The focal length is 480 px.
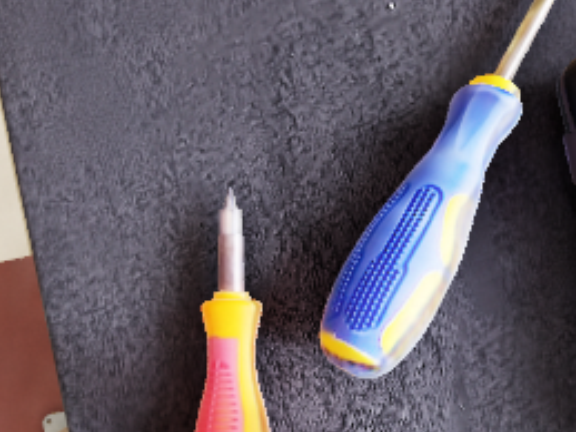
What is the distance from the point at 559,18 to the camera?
0.190 m

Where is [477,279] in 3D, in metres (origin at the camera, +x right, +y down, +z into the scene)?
(0.065, 0.023, 0.171)

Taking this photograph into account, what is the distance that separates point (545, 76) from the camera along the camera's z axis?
18.5cm

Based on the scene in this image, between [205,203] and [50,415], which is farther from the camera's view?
[50,415]

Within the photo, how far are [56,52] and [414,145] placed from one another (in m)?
0.130

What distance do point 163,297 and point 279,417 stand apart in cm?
5.7

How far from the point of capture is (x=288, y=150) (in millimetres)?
174

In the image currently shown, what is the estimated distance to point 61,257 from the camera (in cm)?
15.9

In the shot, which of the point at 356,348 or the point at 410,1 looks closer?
the point at 356,348

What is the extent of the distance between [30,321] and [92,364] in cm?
49.7

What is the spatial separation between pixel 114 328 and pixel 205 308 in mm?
37

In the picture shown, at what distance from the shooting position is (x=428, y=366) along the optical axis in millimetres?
163

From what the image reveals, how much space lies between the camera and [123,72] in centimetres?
17.3

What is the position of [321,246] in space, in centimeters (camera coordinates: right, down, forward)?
(1.1, 1.2, 16.8)

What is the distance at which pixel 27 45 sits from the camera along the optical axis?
0.563ft

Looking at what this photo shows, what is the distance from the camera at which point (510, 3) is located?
0.190m
